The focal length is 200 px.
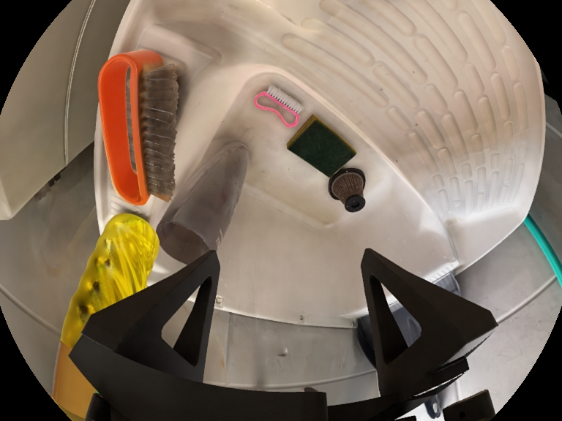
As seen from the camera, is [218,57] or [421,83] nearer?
[218,57]

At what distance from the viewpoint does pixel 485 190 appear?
0.212m

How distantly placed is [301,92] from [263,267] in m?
0.322

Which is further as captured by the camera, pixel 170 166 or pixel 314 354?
pixel 314 354

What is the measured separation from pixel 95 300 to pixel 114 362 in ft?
0.384

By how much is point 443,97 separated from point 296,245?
1.307 ft

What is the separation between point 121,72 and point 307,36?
0.145 metres

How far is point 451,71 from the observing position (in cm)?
10.8

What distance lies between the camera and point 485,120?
4.97 inches

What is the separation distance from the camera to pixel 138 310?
47 mm

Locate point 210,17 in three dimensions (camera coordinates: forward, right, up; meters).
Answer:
(0.111, -0.060, 0.165)

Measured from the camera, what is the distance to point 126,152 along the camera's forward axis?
110 millimetres

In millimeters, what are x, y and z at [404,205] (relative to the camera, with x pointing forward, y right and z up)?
(395, 272, 10)

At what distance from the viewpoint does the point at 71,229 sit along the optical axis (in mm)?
194

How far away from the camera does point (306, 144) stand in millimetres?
363

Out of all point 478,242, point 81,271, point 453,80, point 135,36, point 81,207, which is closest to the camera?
point 135,36

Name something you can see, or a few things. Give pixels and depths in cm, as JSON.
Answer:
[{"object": "orange scrub brush", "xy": [154, 122], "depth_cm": 8.3}, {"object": "pink brush", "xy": [285, 99], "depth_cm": 30.6}, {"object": "grey container", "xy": [199, 226], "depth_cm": 23.2}]

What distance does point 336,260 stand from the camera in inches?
19.56
